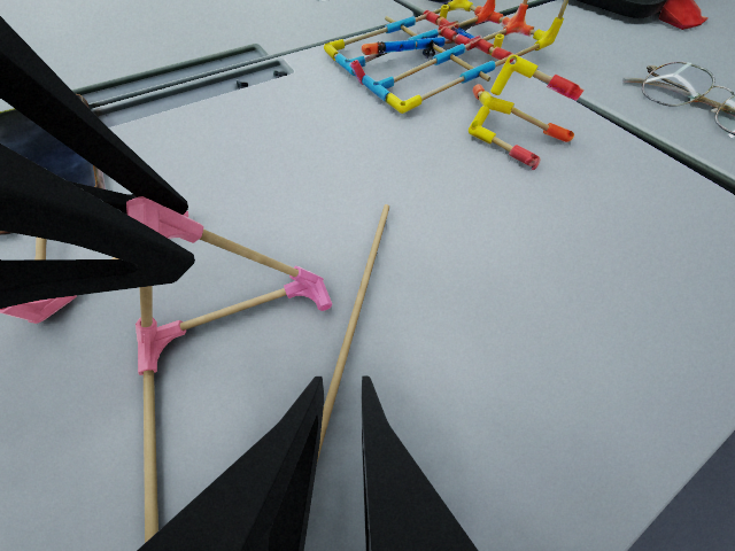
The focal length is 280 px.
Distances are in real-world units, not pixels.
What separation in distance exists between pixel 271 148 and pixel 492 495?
0.955ft

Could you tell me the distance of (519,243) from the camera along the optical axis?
0.20 meters

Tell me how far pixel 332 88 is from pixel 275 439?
0.34 m

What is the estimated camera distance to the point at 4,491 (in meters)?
0.13

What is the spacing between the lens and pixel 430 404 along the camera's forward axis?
0.15 m

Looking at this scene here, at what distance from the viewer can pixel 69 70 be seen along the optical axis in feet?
1.09

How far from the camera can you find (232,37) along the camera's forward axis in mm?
373

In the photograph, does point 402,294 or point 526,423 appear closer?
point 526,423

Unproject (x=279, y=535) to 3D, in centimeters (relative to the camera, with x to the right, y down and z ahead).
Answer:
(-2.7, 8.1, 8.8)

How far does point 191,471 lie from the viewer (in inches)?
5.40

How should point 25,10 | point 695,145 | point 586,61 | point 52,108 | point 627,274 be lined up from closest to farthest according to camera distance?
point 52,108 → point 627,274 → point 695,145 → point 586,61 → point 25,10

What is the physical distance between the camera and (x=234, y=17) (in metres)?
0.40

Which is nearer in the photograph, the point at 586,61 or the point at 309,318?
the point at 309,318

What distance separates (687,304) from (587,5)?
1.638ft

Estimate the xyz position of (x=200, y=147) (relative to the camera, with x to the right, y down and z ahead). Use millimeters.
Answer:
(-153, -117, 260)

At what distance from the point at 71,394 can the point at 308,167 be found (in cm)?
21.4

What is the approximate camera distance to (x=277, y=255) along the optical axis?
0.656 feet
